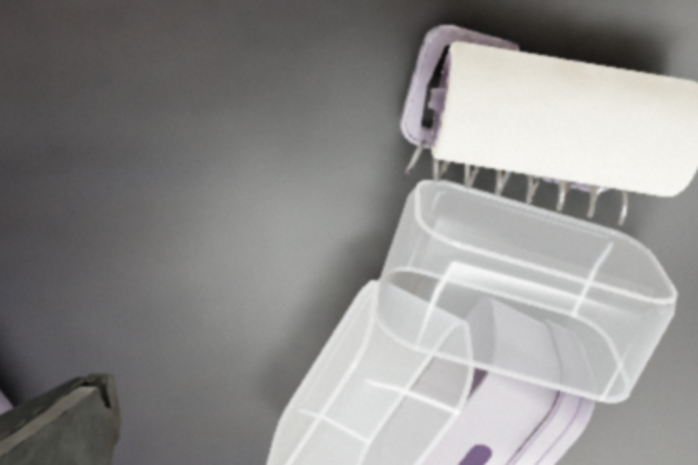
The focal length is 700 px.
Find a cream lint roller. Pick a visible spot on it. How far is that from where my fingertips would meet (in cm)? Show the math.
Where the fingertips would meet: at (416, 426), depth ≈ 9.6 cm
Cream lint roller: at (543, 130), depth ≈ 16.5 cm
Forward = object depth − fingertip depth = 16.5 − 9.6 = 6.9 cm
Right of the fingertips ≈ 3.4 cm
Down from the fingertips ≈ -4.8 cm
Total distance = √(forward² + right² + down²) = √(6.9² + 3.4² + (-4.8)²) = 9.1 cm
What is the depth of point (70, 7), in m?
0.193
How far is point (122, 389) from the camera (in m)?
0.247
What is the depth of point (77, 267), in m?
0.227
